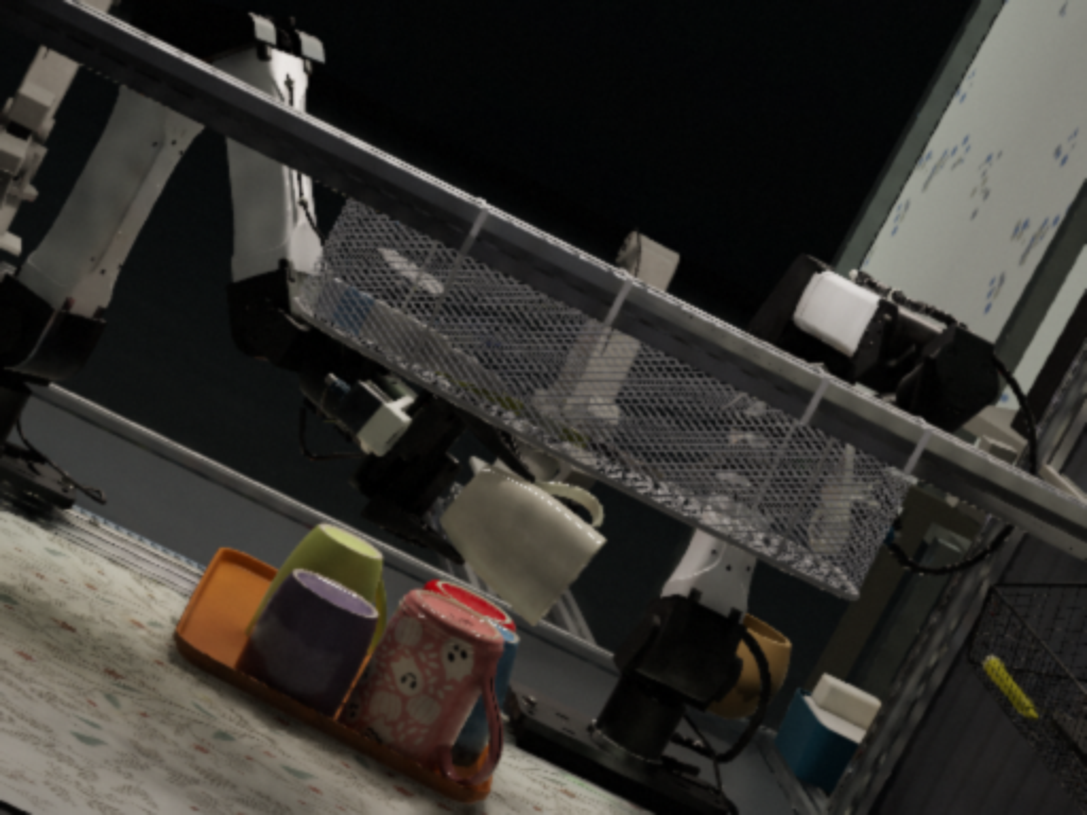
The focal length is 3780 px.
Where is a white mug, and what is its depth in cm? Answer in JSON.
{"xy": [502, 540], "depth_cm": 272.6}
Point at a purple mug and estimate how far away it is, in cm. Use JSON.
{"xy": [321, 659], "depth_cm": 285.0}
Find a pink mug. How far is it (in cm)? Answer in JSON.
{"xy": [406, 707], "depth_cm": 285.0}
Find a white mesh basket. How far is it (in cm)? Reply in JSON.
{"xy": [652, 501], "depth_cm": 233.7}
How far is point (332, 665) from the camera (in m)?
2.855
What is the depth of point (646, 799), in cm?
316.7
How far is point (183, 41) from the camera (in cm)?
293.1
